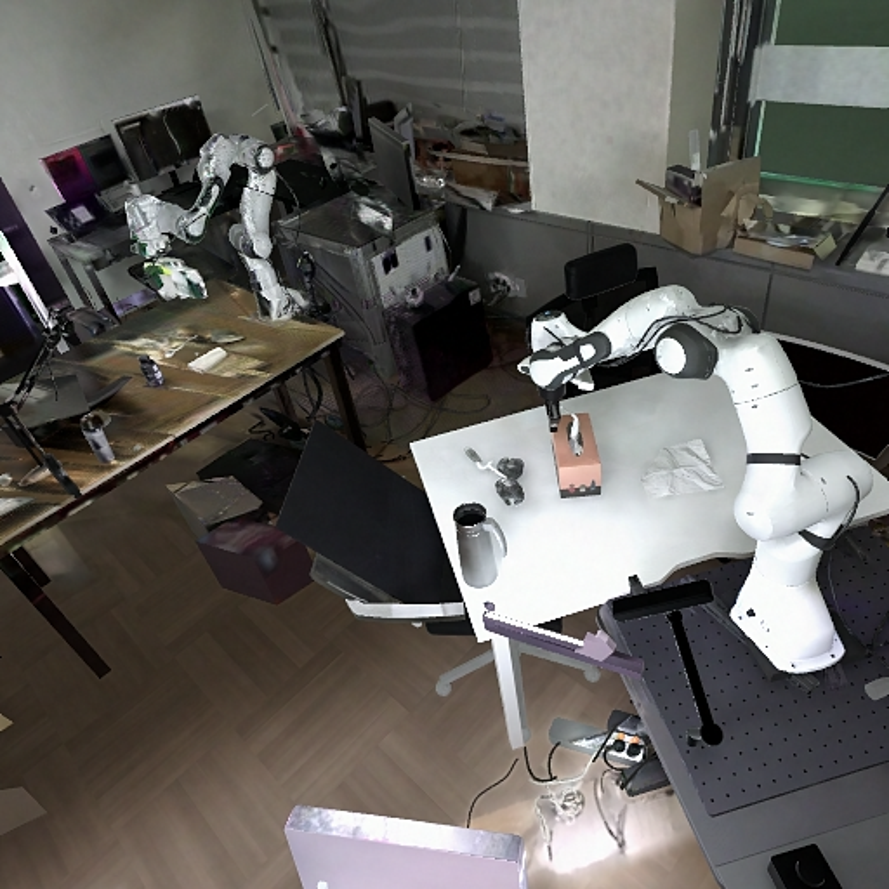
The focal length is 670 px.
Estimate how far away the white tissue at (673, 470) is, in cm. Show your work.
Real size ~ 21.0 cm
Edge pixels: (640, 477), (711, 463)
Size in pixels = sqrt((711 - 640)**2 + (477 - 463)**2) = 72 px
Depth = focal length * real size / size in pixels = 670 * 21.0 / 72 = 195.4 cm
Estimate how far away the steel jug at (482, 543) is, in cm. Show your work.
Real size ~ 11.7 cm
Edge pixels: (458, 547), (505, 541)
Size in pixels = sqrt((505 - 458)**2 + (547 - 541)**2) = 47 px
Depth = focal length * real size / size in pixels = 670 * 11.7 / 47 = 166.8 cm
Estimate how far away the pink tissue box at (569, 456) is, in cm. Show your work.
Real size ~ 12.9 cm
Edge pixels: (553, 459), (597, 452)
Size in pixels = sqrt((597 - 553)**2 + (459 - 452)**2) = 45 px
Depth = focal length * real size / size in pixels = 670 * 12.9 / 45 = 192.1 cm
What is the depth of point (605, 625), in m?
1.51
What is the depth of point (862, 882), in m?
1.07
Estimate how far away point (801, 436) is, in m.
1.14
